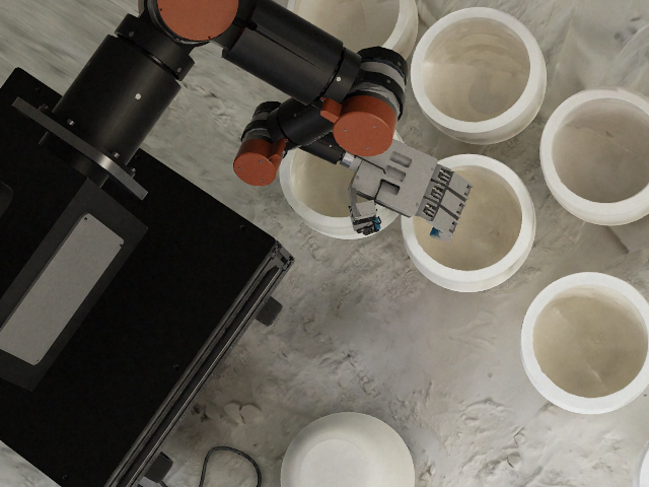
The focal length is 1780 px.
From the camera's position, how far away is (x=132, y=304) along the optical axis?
112.36 inches

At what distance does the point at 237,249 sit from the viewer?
283.9 cm

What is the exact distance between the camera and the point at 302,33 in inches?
99.45

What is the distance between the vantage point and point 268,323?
309.3 cm

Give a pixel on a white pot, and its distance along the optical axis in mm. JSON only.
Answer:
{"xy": [466, 87], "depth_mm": 3191}

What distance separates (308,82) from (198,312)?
0.483 metres

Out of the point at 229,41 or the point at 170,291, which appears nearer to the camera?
the point at 229,41

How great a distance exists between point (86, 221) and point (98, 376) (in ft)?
1.339

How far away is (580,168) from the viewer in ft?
10.156

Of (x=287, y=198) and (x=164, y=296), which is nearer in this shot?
(x=164, y=296)

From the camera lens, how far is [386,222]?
3.062 meters

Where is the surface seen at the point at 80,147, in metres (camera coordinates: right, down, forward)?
(-0.341, -0.134, 2.480)

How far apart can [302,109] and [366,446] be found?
1.957 feet

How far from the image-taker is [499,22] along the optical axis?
306.6 cm

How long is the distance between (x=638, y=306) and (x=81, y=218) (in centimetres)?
94.4

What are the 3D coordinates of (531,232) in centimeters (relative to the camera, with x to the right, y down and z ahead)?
(34.6, -1.8, 296.1)

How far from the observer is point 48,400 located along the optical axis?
9.333ft

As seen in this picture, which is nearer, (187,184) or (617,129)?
(187,184)
